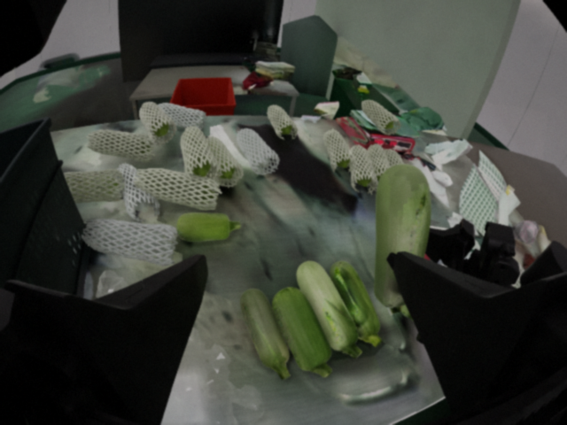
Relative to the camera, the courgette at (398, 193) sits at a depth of 0.239 metres.
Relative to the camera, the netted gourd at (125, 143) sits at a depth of 0.707 metres.
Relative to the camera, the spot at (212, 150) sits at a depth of 0.800 metres.
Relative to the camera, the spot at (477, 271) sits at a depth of 0.231 metres.
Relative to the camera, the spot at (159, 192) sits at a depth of 0.623 metres.
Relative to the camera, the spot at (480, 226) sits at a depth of 0.805 metres.
